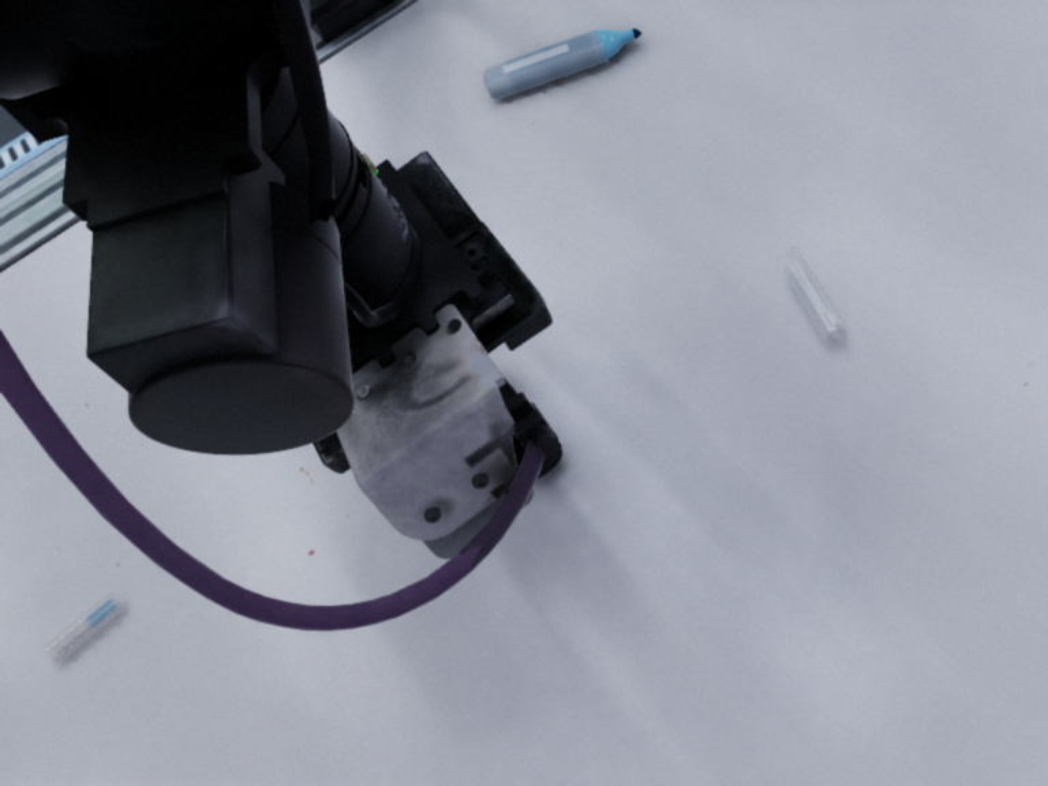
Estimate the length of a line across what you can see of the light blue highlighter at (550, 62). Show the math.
Physical size ≈ 10.5 cm
Edges: (485, 85), (641, 31)
Size in pixels = sqrt((641 - 485)^2 + (85 - 31)^2) = 165 px
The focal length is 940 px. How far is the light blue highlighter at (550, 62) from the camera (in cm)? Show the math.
Depth = focal length * physical size / size in pixels = 940 * 10.5 / 165 = 59.8 cm
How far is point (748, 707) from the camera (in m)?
0.383
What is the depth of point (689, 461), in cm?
44.7
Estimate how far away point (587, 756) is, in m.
0.389
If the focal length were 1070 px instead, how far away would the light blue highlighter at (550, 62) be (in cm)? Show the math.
Depth = focal length * physical size / size in pixels = 1070 * 10.5 / 165 = 68.1 cm
